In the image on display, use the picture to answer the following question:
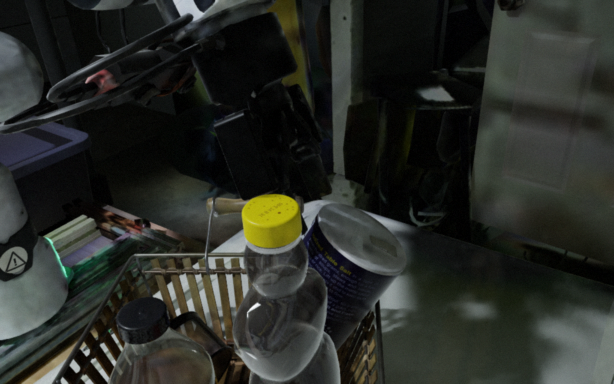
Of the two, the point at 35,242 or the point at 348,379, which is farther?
the point at 35,242

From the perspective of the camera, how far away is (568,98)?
1601 millimetres

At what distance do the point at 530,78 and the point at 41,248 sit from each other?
1.520m

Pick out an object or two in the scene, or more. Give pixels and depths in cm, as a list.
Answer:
- basket [234,375]: 49.4 cm

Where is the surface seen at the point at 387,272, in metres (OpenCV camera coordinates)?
(0.062, 0.062, 0.385)

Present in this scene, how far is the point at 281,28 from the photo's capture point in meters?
0.385

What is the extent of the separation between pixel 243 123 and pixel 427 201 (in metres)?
1.962

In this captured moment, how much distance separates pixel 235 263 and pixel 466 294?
0.907ft

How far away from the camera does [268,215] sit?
286 mm

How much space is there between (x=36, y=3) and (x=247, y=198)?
2.760ft

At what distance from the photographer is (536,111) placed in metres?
1.679

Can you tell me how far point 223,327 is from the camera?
0.564 m

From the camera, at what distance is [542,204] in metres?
1.803

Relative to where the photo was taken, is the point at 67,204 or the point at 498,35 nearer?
the point at 67,204

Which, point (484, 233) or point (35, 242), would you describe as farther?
point (484, 233)

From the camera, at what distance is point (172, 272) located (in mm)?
520

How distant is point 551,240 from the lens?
183.7cm

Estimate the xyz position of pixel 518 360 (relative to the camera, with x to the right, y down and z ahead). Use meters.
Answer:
(0.213, 0.170, 0.504)
